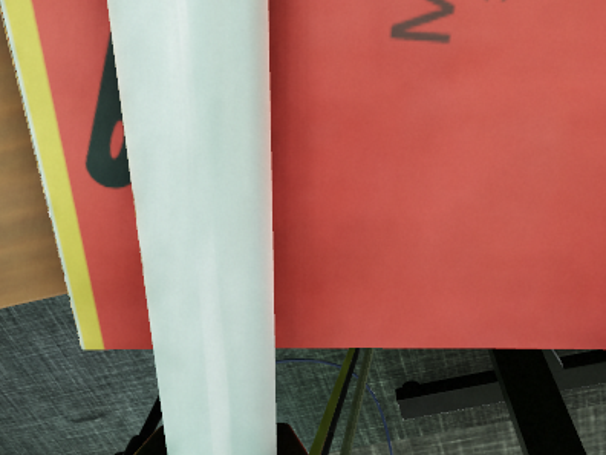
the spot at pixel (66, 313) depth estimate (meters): 1.154
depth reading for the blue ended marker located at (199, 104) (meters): 0.055
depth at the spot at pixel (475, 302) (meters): 0.098
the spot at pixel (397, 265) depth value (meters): 0.093
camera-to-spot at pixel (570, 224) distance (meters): 0.089
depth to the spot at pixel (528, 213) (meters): 0.087
